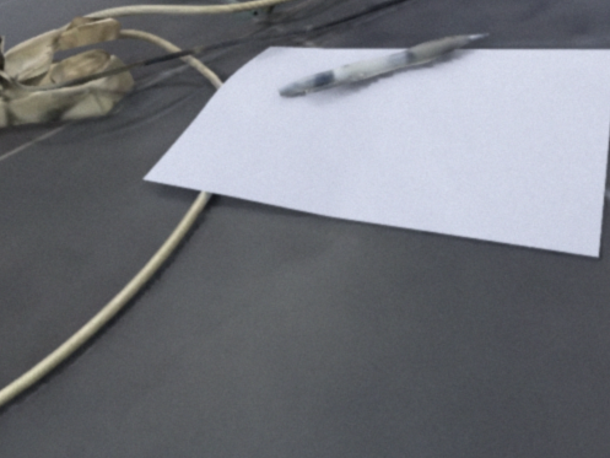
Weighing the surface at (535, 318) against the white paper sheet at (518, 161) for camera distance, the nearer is the surface at (535, 318).
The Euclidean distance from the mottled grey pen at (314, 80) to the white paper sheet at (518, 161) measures 14 cm.
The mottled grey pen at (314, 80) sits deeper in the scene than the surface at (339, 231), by 8 cm.
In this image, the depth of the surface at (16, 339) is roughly 21 cm.
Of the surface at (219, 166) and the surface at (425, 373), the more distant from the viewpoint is the surface at (219, 166).
